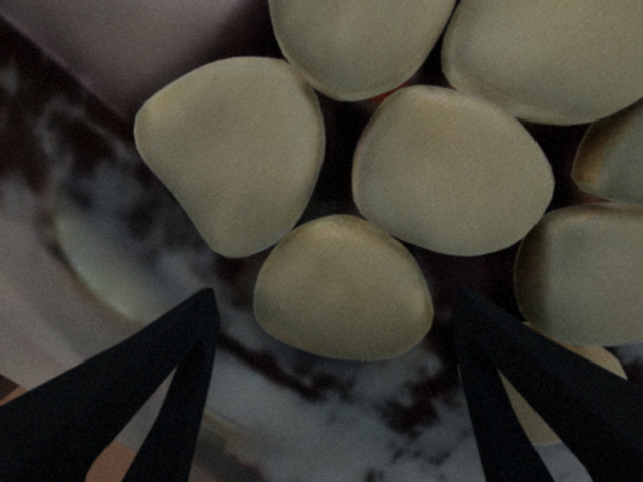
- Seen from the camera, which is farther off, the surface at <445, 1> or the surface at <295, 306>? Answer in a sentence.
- I think the surface at <295, 306>.
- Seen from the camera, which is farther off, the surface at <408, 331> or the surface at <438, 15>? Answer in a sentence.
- I think the surface at <408, 331>.
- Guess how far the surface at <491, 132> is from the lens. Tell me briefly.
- Approximately 9.8 cm.
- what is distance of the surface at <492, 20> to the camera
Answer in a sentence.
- That's 9.2 cm.
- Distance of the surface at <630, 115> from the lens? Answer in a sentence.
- The surface at <630, 115> sits about 10.2 cm away.
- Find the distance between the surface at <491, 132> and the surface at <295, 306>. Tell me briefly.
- ~7.1 cm
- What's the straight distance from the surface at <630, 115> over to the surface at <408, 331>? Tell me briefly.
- 8.2 cm
